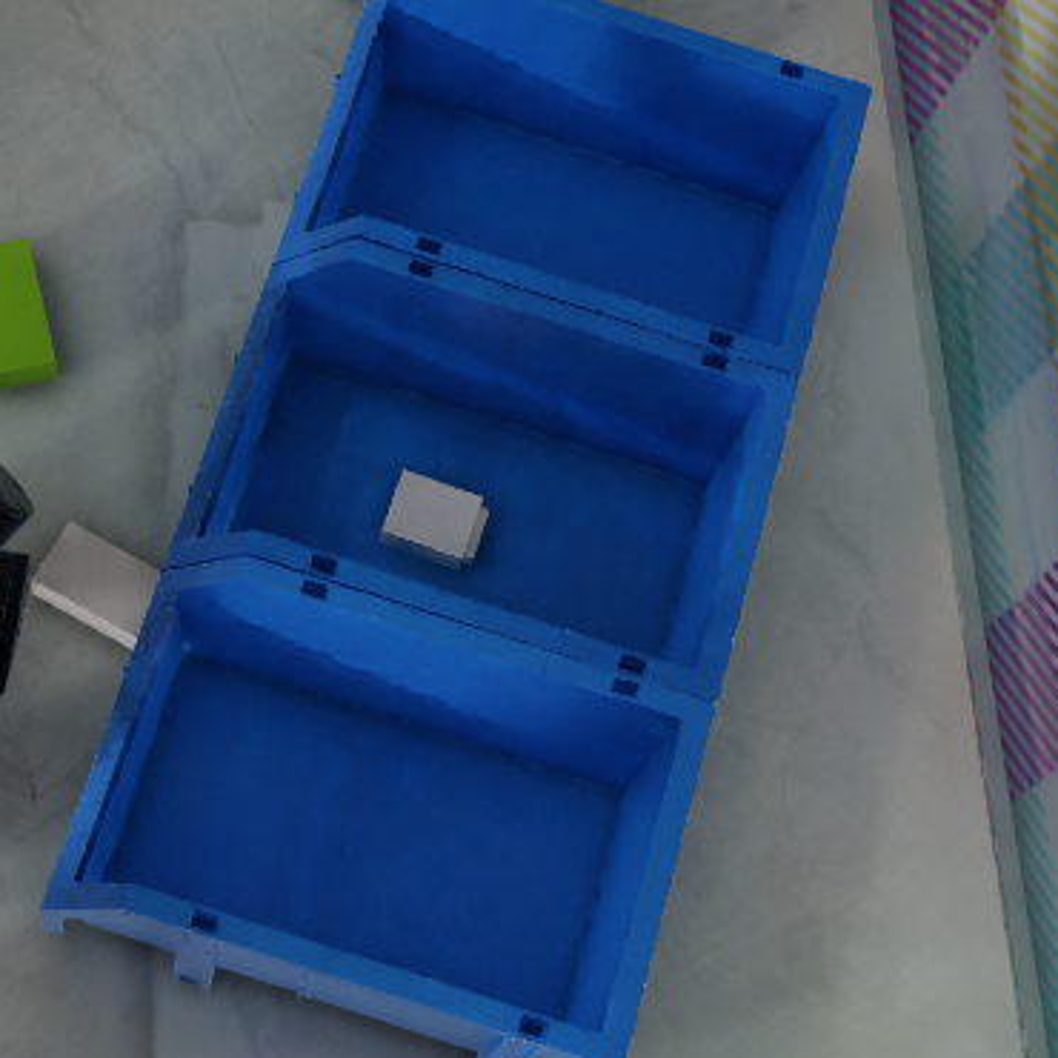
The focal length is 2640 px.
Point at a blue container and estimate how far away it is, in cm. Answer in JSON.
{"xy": [404, 361], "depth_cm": 120.6}
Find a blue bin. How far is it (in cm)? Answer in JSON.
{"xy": [384, 762], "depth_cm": 115.8}
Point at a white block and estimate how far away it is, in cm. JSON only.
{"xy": [115, 610], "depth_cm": 114.9}
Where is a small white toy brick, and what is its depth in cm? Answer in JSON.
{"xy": [458, 521], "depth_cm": 119.2}
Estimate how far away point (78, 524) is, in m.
1.189
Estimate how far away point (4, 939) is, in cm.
111.0
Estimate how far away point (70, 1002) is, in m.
1.102
